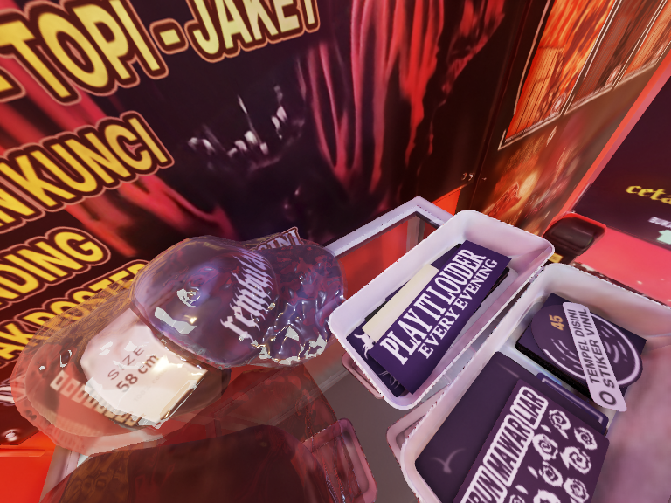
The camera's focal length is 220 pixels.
1. Give me the range from the camera to the long lettered sticker at (462, 273).
0.22 m
2. Distance from camera: which is greater, pixel (668, 145) or pixel (312, 13)?
Pixel (668, 145)
3. Pick the farther one: pixel (310, 204) or pixel (190, 217).
Pixel (310, 204)
4. Find the distance between pixel (607, 289) and the camera.
0.17 m
